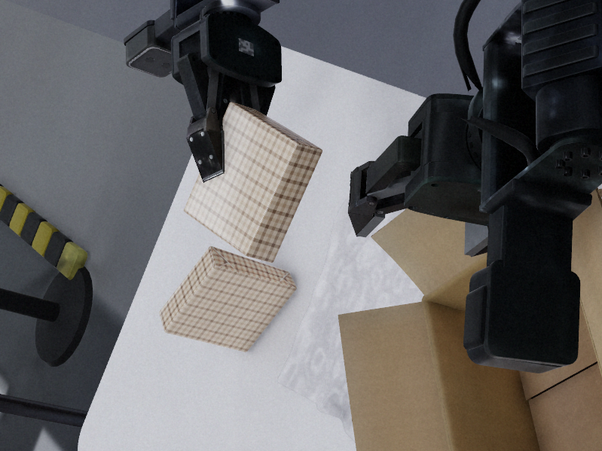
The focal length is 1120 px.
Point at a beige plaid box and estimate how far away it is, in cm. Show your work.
Location: (220, 314)
Opposite edges: (197, 340), (258, 261)
Size in the image = sqrt((258 - 197)^2 + (340 - 261)^2) = 100 px
Actual size ≈ 10.7 cm
Distance = focal length * actual size / size in the image = 1120 * 10.7 / 100 = 119.8 cm
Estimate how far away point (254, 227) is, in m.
0.87
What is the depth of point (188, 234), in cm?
139.2
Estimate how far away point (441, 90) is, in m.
2.37
